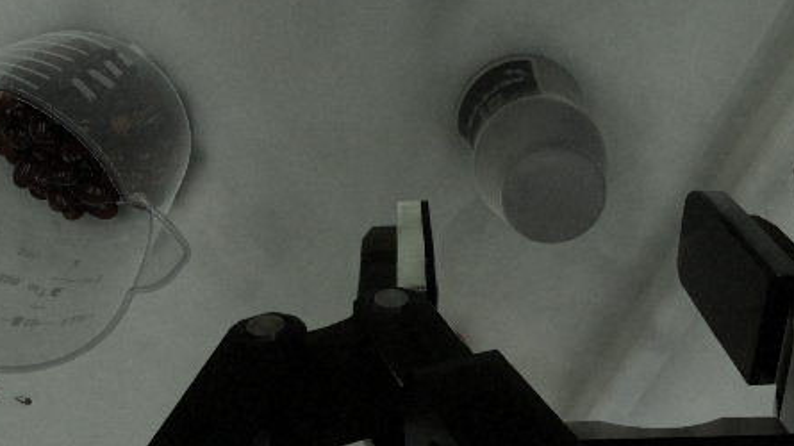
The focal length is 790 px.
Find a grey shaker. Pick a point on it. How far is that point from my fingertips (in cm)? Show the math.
Where the fingertips would meet: pixel (553, 232), depth ≈ 16.9 cm
Grey shaker: pixel (546, 132), depth ≈ 21.1 cm
Forward = object depth − fingertip depth = 21.1 − 16.9 = 4.2 cm
Right of the fingertips ≈ 0.6 cm
Down from the fingertips ≈ -2.4 cm
Total distance = √(forward² + right² + down²) = √(4.2² + 0.6² + (-2.4)²) = 4.9 cm
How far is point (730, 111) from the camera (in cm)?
26.8
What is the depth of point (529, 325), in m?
0.30
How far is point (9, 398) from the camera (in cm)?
31.7
